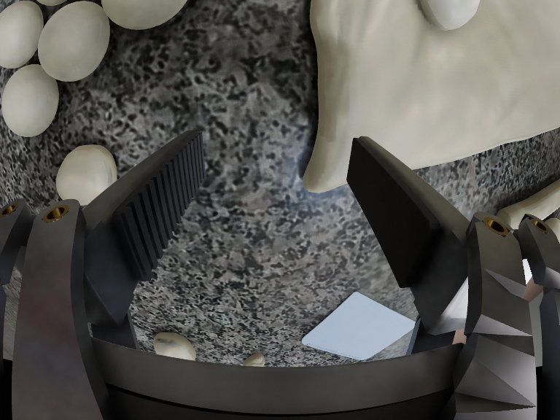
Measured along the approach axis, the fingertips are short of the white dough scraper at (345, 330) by 31 mm.
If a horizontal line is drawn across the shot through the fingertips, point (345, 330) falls below it.
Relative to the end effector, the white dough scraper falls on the right.
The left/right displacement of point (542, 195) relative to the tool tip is 291 mm to the right.
